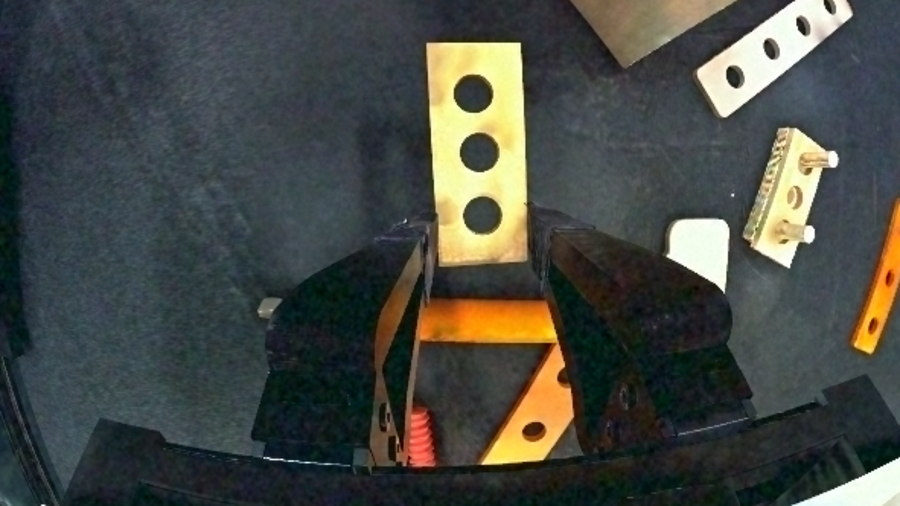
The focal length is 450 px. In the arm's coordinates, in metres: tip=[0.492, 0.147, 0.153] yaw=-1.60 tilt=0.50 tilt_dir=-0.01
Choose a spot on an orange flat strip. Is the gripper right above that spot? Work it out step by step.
Orange flat strip: pixel (874, 308)
Where the gripper would land: (472, 201)
Error right in the image ≈ 0.280 m
Error up in the image ≈ -0.077 m
Image right, in the arm's axes = (cos(yaw), sin(yaw)) = (cos(-1.60), sin(-1.60)) = (-0.029, -1.000)
Image up, in the arm's axes = (-sin(yaw), cos(yaw)) = (1.000, -0.029)
Move = error right × image right + error up × image up = 0.280 × (-0.029, -1.000) + (-0.077) × (1.000, -0.029) = (-0.085, -0.278) m
New position = tip + move = (0.492, 0.147) + (-0.085, -0.278) = (0.407, -0.131) m
Length of the move = √((-0.085)² + (-0.278)²) = 0.291 m
Lined up (within 0.02 m)? 0.291 ≥ 0.02, so no
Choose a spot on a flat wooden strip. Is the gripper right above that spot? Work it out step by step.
Flat wooden strip: pixel (743, 52)
Where the gripper would land: (472, 201)
Error right in the image ≈ 0.149 m
Error up in the image ≈ 0.078 m
Image right, in the arm's axes = (cos(yaw), sin(yaw)) = (cos(-1.60), sin(-1.60)) = (-0.029, -1.000)
Image up, in the arm's axes = (-sin(yaw), cos(yaw)) = (1.000, -0.029)
Move = error right × image right + error up × image up = 0.149 × (-0.029, -1.000) + 0.078 × (1.000, -0.029) = (0.074, -0.151) m
New position = tip + move = (0.492, 0.147) + (0.074, -0.151) = (0.566, -0.004) m
Length of the move = √(0.074² + (-0.151)²) = 0.168 m
Lined up (within 0.02 m)? 0.168 ≥ 0.02, so no
